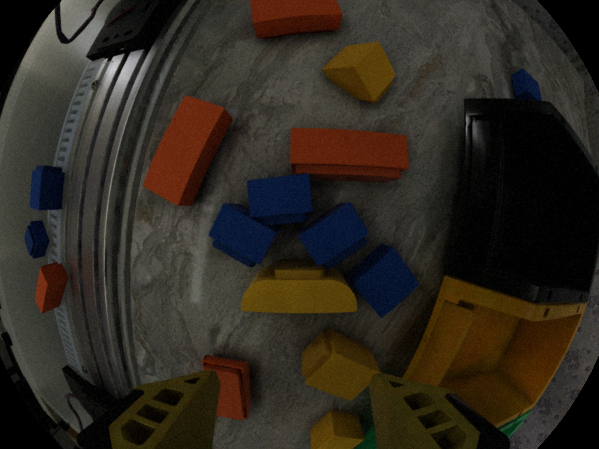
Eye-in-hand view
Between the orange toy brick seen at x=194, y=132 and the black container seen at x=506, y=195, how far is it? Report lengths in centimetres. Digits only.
24.8

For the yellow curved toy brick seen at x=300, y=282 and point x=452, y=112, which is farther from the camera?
point x=452, y=112

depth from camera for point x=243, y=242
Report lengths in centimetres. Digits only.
11.2

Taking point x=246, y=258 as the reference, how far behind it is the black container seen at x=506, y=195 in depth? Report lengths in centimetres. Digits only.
2.3

